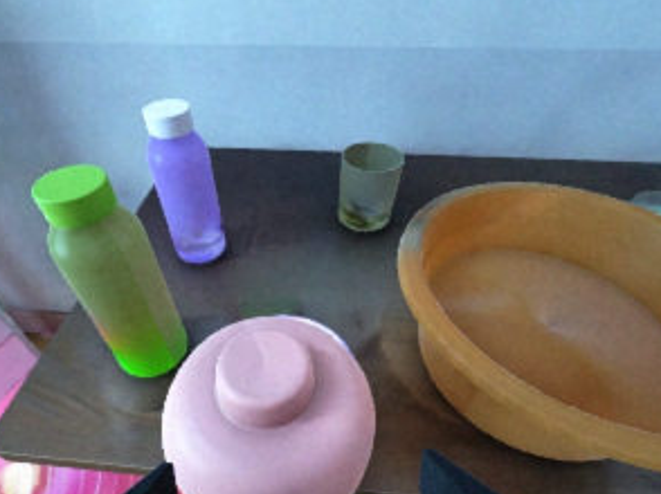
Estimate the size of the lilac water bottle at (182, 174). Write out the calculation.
Actual size ≈ 19.1 cm
Opposite edges: (164, 101), (204, 262)
Size in the image = √((204 - 164)² + (262 - 101)²) = 166 px
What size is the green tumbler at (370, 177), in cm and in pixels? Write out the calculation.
Actual size ≈ 12.6 cm
Opposite edges: (365, 231), (374, 141)
Size in the image = √((374 - 365)² + (231 - 141)²) = 90 px
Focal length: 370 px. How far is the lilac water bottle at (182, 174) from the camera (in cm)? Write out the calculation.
Distance from the camera = focal length × actual size / size in the image = 370 × 19.1 / 166 = 42.6 cm
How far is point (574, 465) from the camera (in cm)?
31.7
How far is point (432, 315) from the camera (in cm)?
27.7
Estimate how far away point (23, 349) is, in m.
0.90
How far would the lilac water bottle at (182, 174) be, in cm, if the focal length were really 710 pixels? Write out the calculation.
Distance from the camera = focal length × actual size / size in the image = 710 × 19.1 / 166 = 81.7 cm
